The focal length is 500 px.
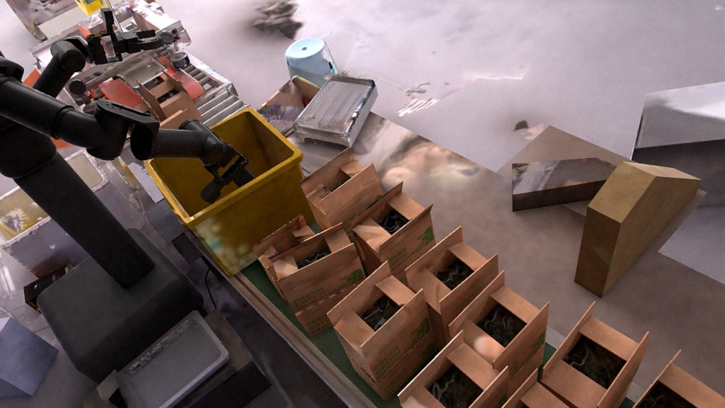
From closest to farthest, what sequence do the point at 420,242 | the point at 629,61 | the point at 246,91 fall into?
the point at 420,242 → the point at 629,61 → the point at 246,91

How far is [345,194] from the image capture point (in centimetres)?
131.6

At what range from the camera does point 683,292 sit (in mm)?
1284

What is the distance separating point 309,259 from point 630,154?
1.514 metres

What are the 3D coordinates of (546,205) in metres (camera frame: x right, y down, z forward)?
(0.570, 0.003, 1.550)

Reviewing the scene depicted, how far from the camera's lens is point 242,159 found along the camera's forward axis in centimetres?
151.9

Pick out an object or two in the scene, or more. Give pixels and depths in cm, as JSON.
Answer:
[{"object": "carton", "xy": [402, 228], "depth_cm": 121.3}, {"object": "silvery-grey box", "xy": [346, 115], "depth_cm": 196.3}, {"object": "yellowish-tan block", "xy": [660, 189], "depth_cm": 117.5}, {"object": "grey crate", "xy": [146, 389], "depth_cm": 159.7}]

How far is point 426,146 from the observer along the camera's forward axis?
72.89 inches

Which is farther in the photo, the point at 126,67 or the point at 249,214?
the point at 126,67

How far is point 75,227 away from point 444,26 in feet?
7.712

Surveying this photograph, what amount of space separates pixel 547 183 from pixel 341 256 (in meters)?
0.701

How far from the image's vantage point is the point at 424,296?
1.087 m

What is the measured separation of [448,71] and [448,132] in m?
0.515

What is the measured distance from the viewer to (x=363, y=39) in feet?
10.395

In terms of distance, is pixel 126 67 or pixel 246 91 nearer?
pixel 126 67

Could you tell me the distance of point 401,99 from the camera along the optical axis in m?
2.668

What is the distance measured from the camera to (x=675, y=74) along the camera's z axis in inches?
92.72

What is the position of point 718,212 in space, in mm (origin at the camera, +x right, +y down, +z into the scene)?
(1291, 32, 1820)
